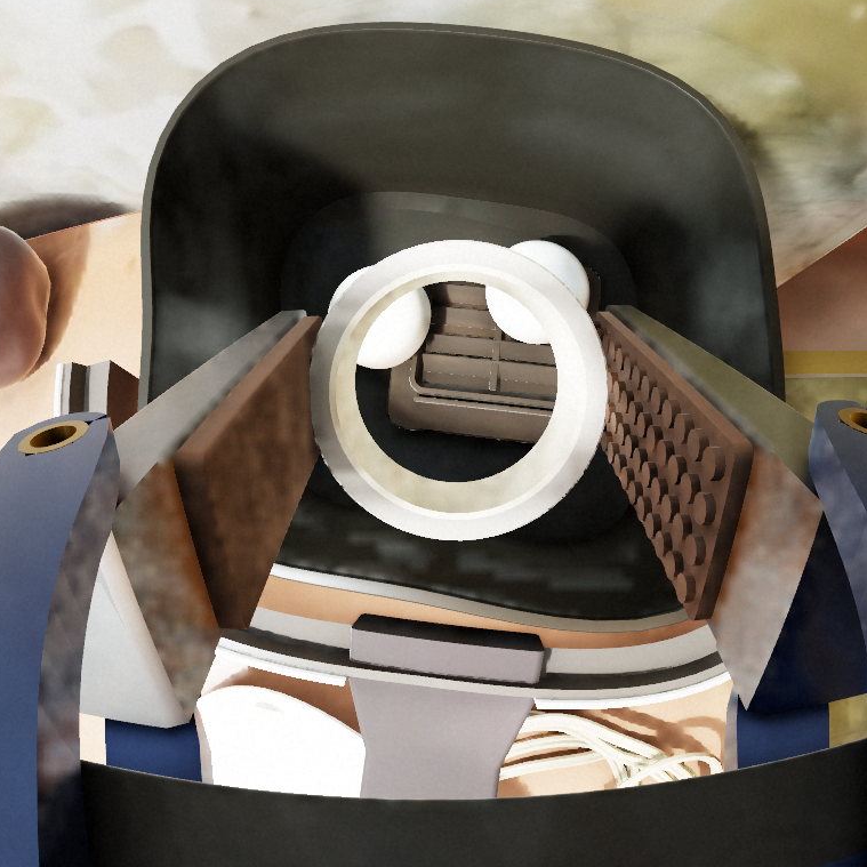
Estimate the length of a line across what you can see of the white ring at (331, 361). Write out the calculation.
Physical span: about 4.5 cm
Edges: (459, 240), (459, 540)
Span in pixels = 540 - 240 = 300 px
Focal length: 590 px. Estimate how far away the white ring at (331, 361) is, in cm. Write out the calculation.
Depth = focal length * physical span / span in pixels = 590 * 4.5 / 300 = 8.8 cm
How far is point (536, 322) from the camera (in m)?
0.202
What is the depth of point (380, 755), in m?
0.129
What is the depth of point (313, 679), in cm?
12.6
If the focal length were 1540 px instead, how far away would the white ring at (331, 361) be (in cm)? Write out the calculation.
Depth = focal length * physical span / span in pixels = 1540 * 4.5 / 300 = 23.1 cm
